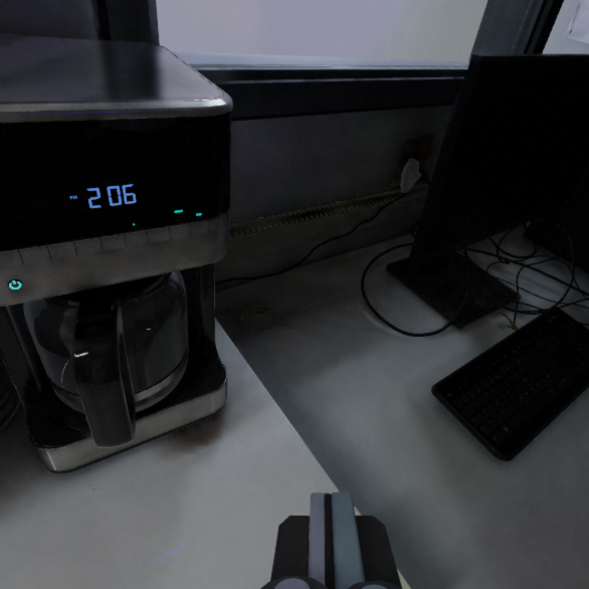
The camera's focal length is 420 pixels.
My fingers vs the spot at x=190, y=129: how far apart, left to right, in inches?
Best guess: 3.6 in left.
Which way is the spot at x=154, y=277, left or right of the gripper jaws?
Left for the spot at x=154, y=277.
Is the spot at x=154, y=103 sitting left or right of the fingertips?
That's left.
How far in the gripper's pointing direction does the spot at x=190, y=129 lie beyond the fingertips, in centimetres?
About 17.9 cm, forward only.
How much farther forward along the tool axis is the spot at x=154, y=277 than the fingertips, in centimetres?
27.5 cm.
